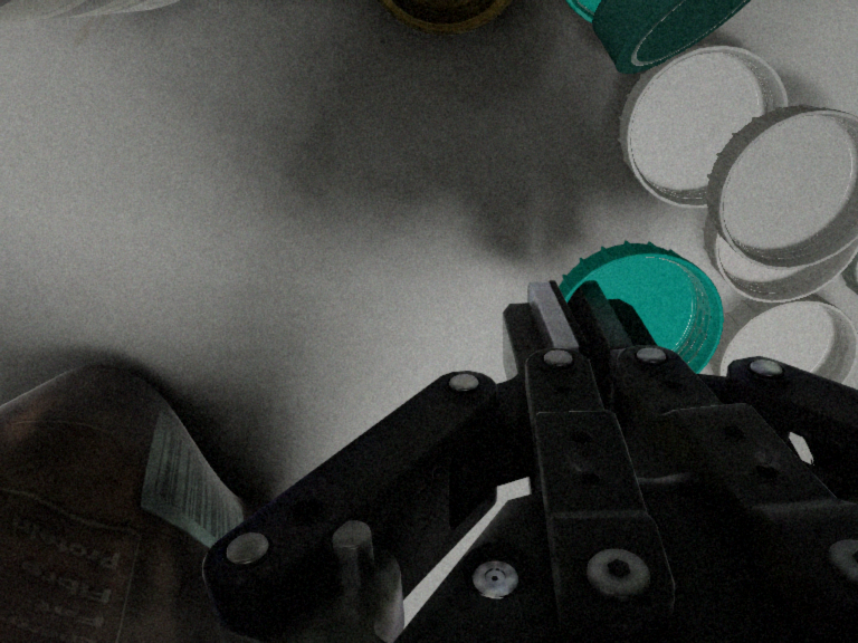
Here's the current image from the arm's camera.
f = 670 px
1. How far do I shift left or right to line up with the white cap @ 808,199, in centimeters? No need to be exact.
To be in line with the white cap @ 808,199, the fingertips should slide 7 centimeters to the right.
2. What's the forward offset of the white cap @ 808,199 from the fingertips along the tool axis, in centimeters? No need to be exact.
Looking down the gripper's axis, the fingertips are behind the white cap @ 808,199 by 2 centimeters.
